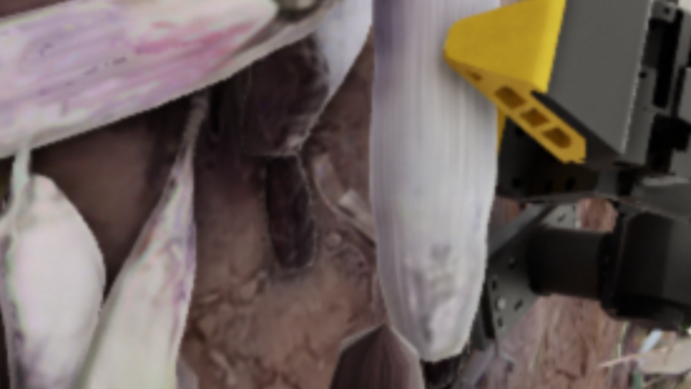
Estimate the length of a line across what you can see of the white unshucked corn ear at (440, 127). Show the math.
Physical size ≈ 4.9 cm
Edges: (371, 127), (496, 128)
Size in the image = sqrt((496 - 371)^2 + (128 - 127)^2) = 125 px
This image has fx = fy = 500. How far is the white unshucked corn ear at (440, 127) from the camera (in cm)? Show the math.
Distance from the camera = focal length * physical size / size in the image = 500 * 4.9 / 125 = 19.6 cm
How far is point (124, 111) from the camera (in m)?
0.238
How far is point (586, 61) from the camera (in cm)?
16.4
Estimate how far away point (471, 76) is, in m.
0.178
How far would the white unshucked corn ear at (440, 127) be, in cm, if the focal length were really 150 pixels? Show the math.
Distance from the camera = focal length * physical size / size in the image = 150 * 4.9 / 125 = 5.9 cm
